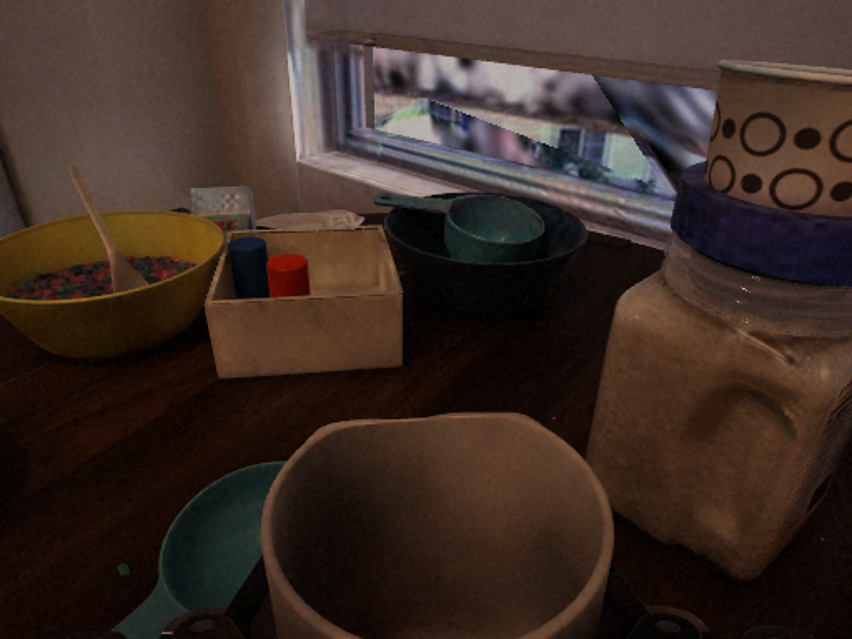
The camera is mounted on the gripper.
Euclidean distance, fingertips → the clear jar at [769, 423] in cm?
16.9
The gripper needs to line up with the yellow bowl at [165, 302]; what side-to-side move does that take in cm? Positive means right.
-18.6
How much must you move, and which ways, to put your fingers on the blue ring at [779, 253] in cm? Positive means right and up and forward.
13.5, 9.5, 6.5
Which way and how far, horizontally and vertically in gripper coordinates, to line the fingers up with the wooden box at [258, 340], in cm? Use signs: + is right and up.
-11.8, 4.8
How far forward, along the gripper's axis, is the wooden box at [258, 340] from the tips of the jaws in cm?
24.6
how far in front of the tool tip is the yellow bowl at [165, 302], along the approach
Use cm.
25.7
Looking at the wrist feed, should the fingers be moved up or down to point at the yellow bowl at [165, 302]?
up
